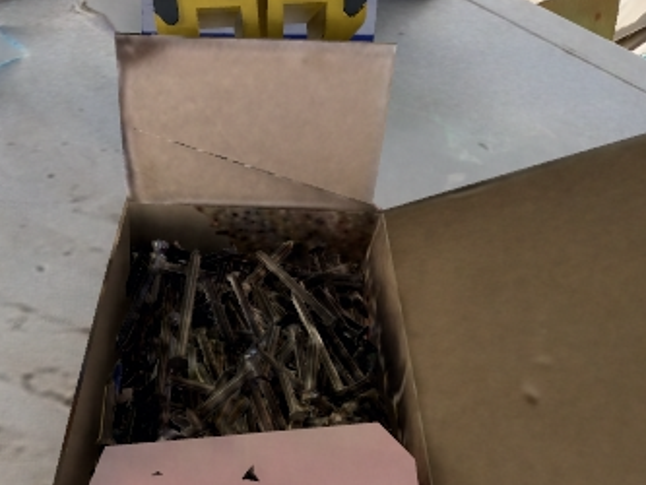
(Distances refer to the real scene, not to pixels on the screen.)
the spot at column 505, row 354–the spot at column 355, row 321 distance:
5 centimetres
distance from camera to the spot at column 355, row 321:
21 centimetres
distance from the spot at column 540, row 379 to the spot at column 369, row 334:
6 centimetres
